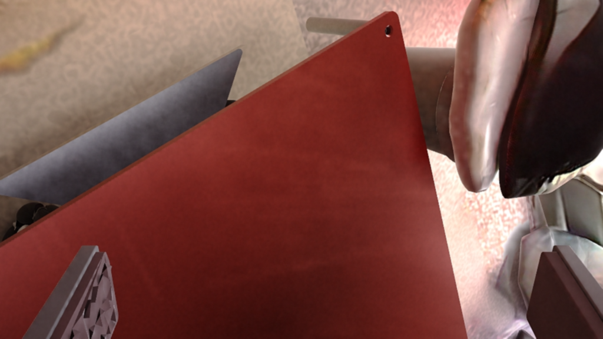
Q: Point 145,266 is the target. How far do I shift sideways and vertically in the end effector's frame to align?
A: You'd move 145 millimeters left and 237 millimeters down.
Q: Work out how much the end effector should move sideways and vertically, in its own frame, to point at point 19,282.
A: The alignment correction needed for point 19,282 in the end effector's frame is 227 millimeters left and 207 millimeters down.
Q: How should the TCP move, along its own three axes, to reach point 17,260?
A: Go 226 millimeters left, 188 millimeters down and 259 millimeters forward.
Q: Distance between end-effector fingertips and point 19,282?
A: 399 millimeters away.
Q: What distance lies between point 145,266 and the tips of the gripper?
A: Point 145,266 is 420 millimeters away.
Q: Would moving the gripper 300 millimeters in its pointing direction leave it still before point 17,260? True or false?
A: False
